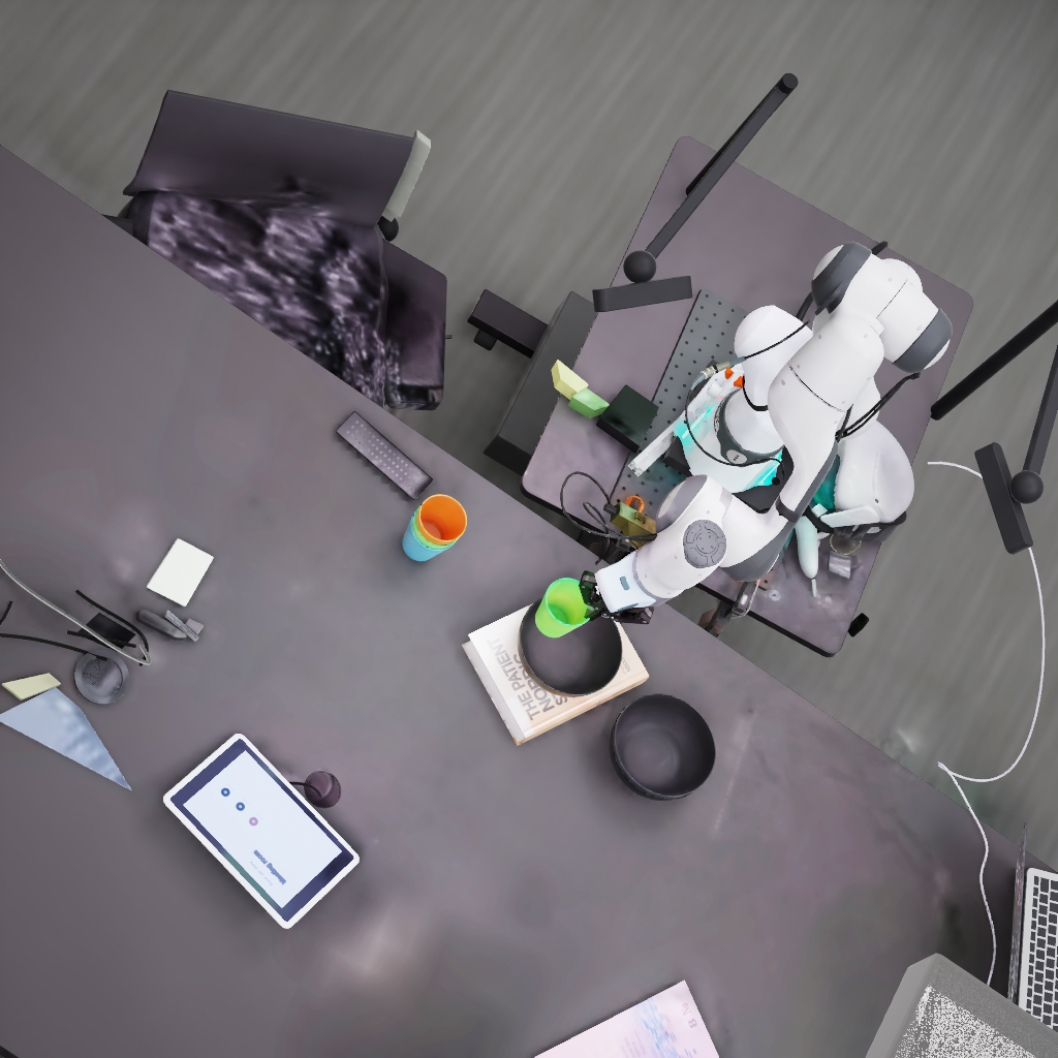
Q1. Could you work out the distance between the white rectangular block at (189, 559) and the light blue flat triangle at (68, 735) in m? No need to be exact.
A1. They're about 0.3 metres apart.

